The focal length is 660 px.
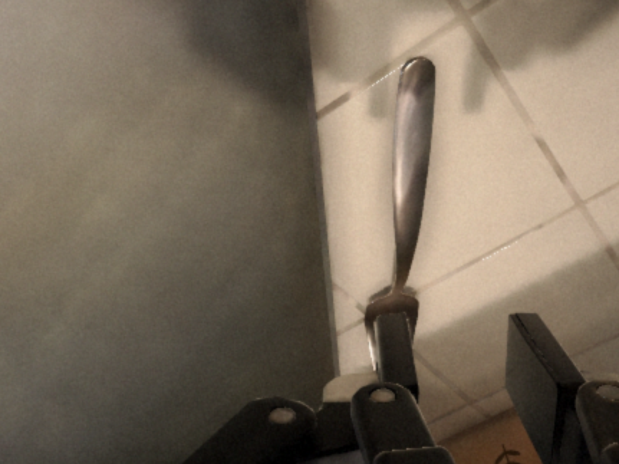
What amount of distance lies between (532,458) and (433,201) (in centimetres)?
18.8

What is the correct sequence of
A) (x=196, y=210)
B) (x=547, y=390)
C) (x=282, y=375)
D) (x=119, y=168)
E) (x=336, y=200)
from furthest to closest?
1. (x=282, y=375)
2. (x=336, y=200)
3. (x=196, y=210)
4. (x=119, y=168)
5. (x=547, y=390)

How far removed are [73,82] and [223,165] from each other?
54 mm

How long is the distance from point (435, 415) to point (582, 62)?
23.9 centimetres

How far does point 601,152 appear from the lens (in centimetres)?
26.4

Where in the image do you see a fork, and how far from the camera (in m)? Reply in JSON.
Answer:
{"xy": [408, 167], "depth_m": 0.252}

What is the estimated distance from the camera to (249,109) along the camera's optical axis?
0.211 metres

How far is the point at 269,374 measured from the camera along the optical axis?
30.6 cm

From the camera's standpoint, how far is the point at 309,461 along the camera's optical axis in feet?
0.370

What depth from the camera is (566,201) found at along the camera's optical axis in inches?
11.12

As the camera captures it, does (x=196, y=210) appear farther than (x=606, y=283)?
No

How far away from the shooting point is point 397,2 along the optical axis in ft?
0.701

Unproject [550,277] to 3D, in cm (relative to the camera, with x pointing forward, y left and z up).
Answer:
(31.7, -11.8, -2.3)

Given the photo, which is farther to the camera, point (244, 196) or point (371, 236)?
point (371, 236)

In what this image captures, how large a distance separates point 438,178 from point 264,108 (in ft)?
0.288

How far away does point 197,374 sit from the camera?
0.946 feet

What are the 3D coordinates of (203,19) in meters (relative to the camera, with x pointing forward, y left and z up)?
(0.187, 0.030, 0.060)

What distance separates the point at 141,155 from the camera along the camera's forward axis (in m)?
0.209
